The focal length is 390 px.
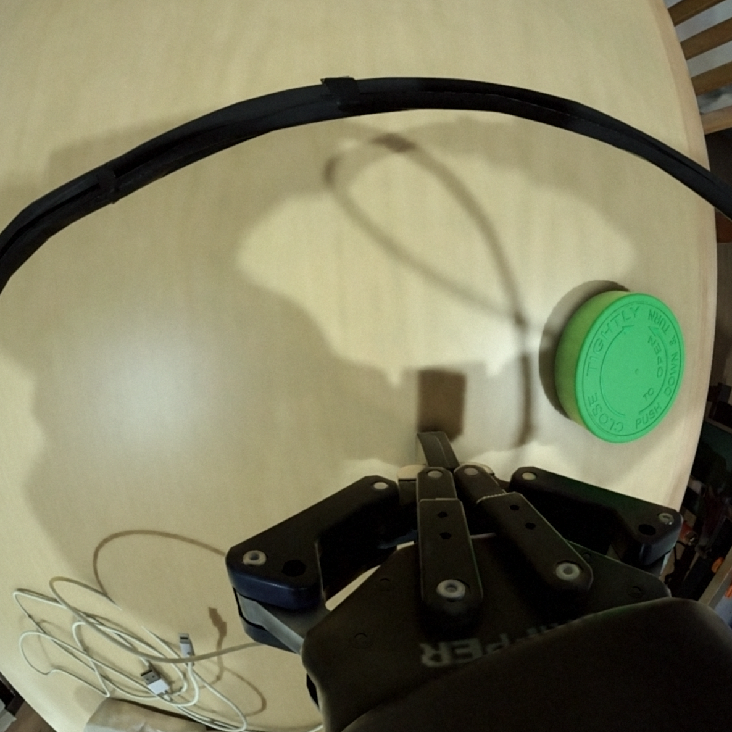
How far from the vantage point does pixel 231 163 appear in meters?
0.142

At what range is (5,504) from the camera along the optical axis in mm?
177

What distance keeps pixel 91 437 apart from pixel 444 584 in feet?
0.618

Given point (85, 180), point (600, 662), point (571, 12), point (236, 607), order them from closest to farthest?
point (600, 662)
point (85, 180)
point (571, 12)
point (236, 607)

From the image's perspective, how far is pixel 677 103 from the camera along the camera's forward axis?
133 millimetres

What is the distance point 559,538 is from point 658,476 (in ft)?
0.548

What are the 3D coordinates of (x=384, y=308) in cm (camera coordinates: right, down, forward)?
(0.8, -2.3, 15.6)

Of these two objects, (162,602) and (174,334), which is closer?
(174,334)

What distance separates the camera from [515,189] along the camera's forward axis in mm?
146

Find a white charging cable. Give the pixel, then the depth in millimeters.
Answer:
(154, 681), 199 millimeters

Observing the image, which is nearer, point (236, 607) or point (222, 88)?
point (222, 88)

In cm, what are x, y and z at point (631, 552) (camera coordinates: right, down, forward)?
(6.9, 4.9, 7.7)

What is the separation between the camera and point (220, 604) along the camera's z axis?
19.0 centimetres

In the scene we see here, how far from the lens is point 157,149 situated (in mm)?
64

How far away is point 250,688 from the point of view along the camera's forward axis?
211 mm

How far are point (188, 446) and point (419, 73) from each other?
200 mm

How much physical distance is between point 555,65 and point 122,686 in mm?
550

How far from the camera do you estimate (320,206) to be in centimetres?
14.7

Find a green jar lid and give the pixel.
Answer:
(603,395)
